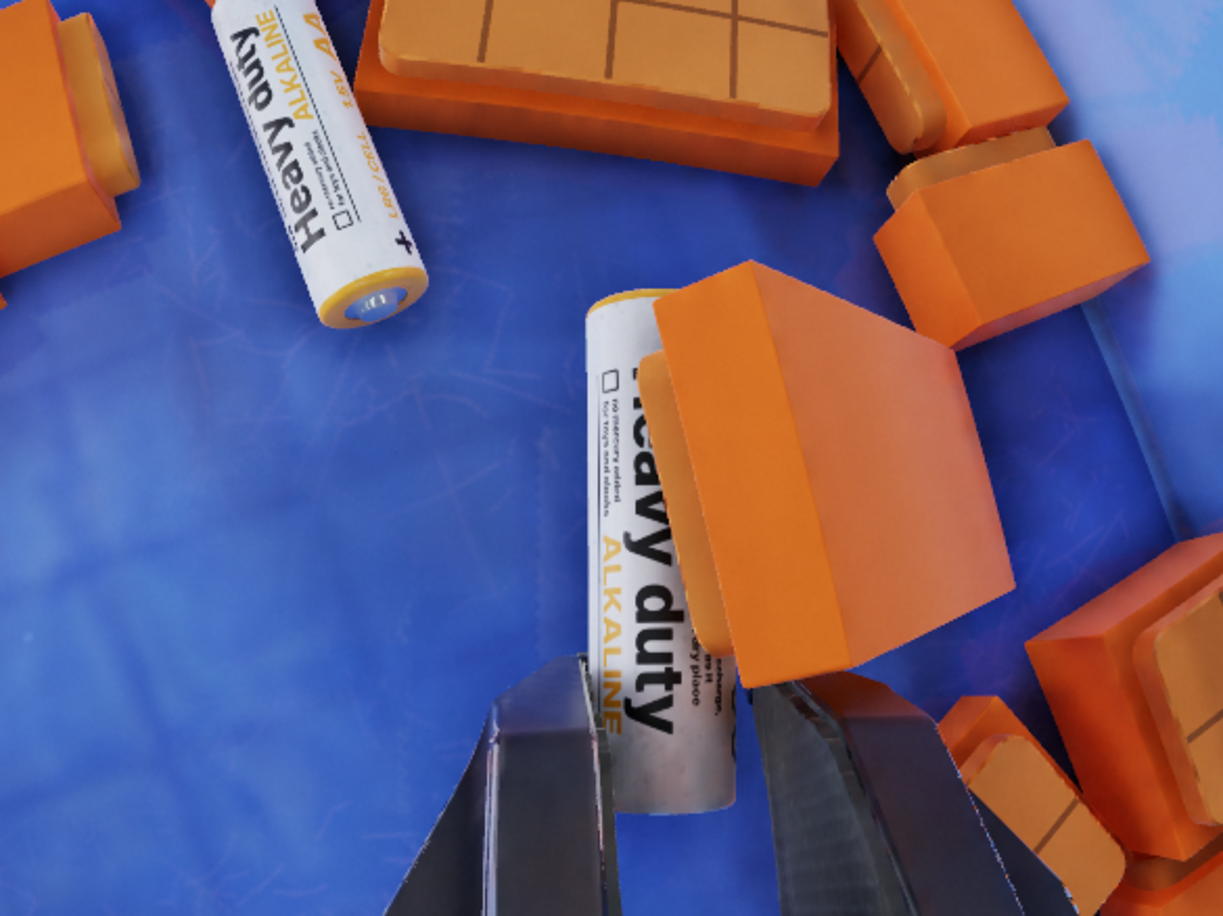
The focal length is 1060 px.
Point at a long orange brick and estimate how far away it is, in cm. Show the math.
Pixel: (831, 408)
Edge pixels: (769, 268), (868, 660)
Size in pixels = √((868 - 769)² + (660 - 268)²) = 404 px
Actual size ≈ 3.2 cm
Depth = focal length · actual size / size in pixels = 1060 · 3.2 / 404 = 8.4 cm
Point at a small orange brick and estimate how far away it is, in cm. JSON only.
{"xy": [1050, 237], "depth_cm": 12.3}
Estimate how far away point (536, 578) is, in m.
0.128
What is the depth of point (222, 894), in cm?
11.9
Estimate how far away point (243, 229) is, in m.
0.136
